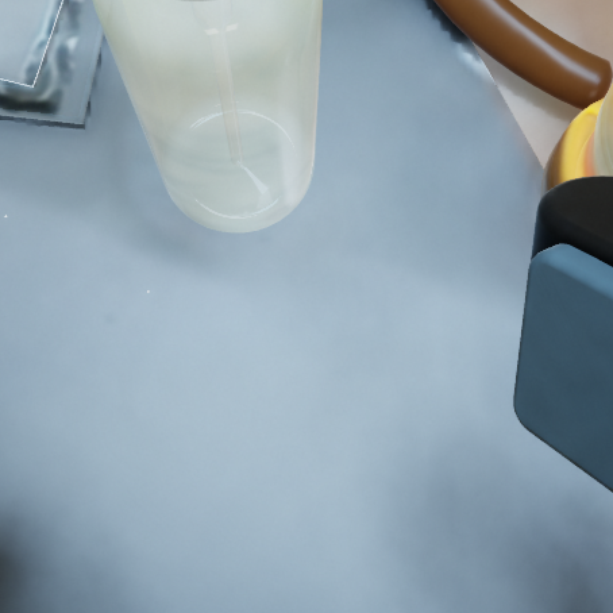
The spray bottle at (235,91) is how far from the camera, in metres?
It's roughly 0.134 metres from the lens.
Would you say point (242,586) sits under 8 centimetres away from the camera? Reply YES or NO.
NO
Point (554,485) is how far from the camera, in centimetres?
Looks like 19.2 centimetres.
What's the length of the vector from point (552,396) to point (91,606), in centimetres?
I'd say 12.3 centimetres.
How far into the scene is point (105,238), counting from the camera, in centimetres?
I'd say 20.3 centimetres.
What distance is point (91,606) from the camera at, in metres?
Somewhere near 0.186 metres.
